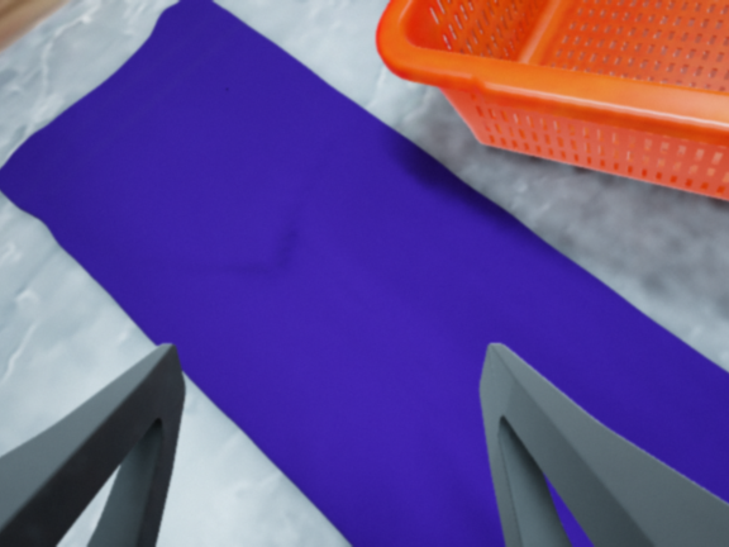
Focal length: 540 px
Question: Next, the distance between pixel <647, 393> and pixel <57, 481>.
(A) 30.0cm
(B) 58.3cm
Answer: A

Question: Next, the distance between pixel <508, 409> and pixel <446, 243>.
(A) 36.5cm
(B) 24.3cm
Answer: B

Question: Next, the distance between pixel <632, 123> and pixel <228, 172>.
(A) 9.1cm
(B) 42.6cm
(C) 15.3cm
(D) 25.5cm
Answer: D

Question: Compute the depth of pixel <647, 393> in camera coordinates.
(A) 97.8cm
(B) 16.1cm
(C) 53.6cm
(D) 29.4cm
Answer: D

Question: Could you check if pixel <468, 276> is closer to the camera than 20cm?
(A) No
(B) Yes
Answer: A

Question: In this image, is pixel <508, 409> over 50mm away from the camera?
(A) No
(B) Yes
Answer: B

